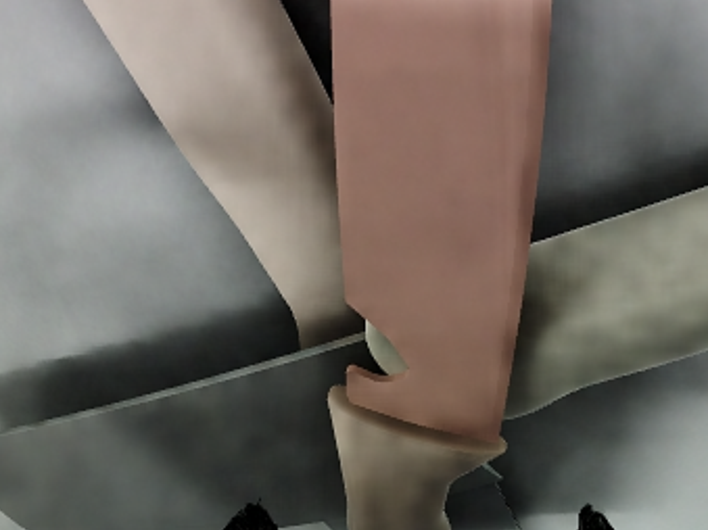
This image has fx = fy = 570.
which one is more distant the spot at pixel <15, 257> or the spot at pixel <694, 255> The spot at pixel <15, 257>
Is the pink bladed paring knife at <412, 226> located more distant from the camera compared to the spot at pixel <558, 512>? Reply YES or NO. NO
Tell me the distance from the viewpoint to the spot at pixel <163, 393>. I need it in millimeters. 95 millimeters
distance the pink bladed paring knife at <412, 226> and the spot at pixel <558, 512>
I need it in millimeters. 117 millimeters
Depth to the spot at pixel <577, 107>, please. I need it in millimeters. 78 millimeters
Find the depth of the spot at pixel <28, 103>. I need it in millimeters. 90 millimeters
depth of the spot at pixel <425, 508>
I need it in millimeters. 96 millimeters
